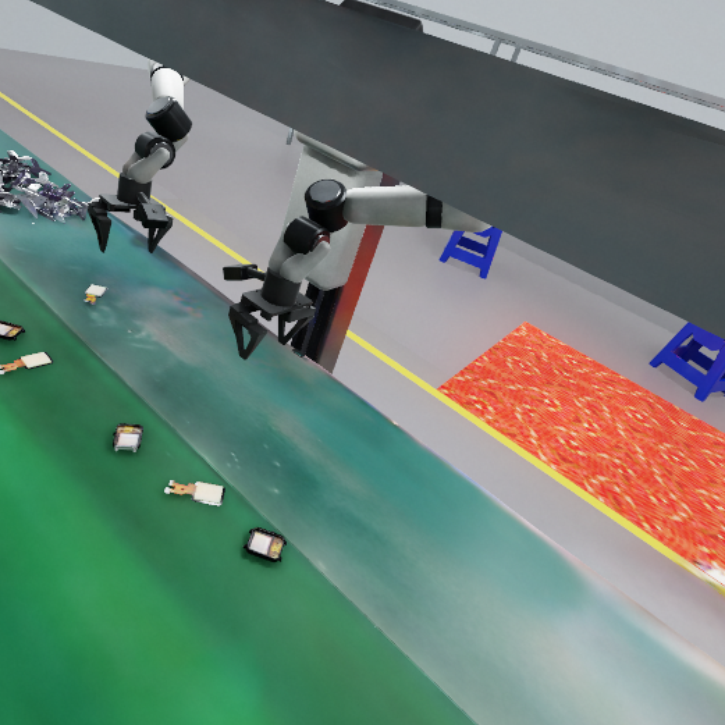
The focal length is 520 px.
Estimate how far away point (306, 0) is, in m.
0.726
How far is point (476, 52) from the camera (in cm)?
60.6
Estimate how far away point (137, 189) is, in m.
0.933
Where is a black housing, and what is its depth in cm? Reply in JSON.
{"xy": [267, 547], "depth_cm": 67.0}
